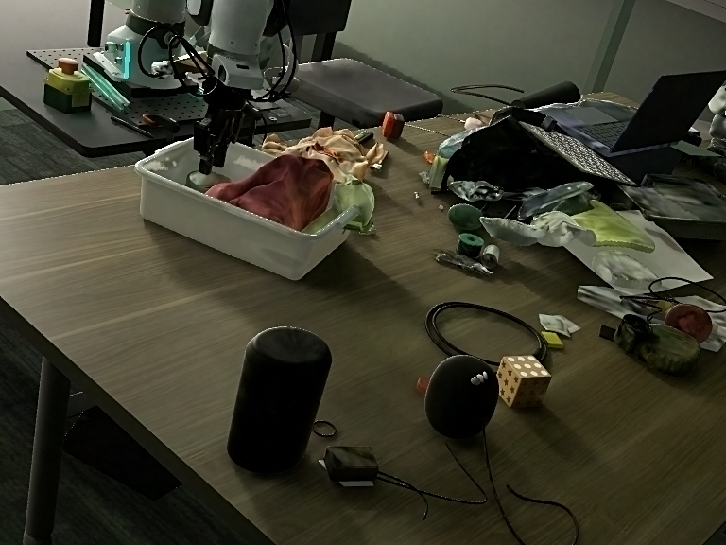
From the image, the width of the black speaker @ (284, 356) is estimated at 0.10 m.
Comparing how far the black speaker @ (284, 356) and the white plastic bin @ (300, 254) are from the camera, the farther is the white plastic bin.
Of the white cloth @ (566, 227) and the laptop @ (677, 104), the one in front from the camera's view is the white cloth.
By my estimate, the black coiled cable @ (465, 305) is 1.69 m from the camera.
The actual length of the black speaker @ (284, 356) is close to 0.18 m.
